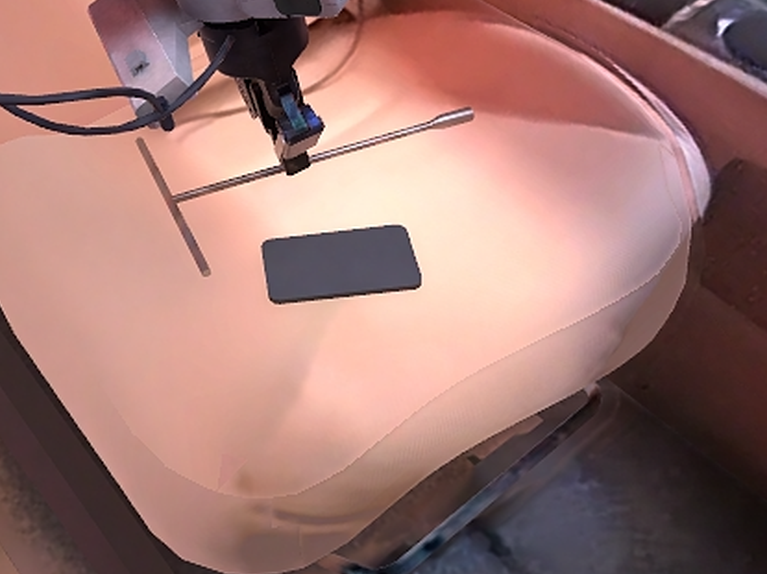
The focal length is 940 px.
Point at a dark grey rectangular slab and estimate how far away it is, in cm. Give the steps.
Position in the image: (304, 257)
Edge pixels: (264, 272), (415, 255)
Apparent size = √((415 - 264)² + (272 - 255)²) = 152 px
Physical size ≈ 12.1 cm
Distance from the camera = focal length · physical size / apparent size = 940 · 12.1 / 152 = 74.8 cm
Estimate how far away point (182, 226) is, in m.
0.70
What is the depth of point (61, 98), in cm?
49.2
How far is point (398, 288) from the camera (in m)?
0.72
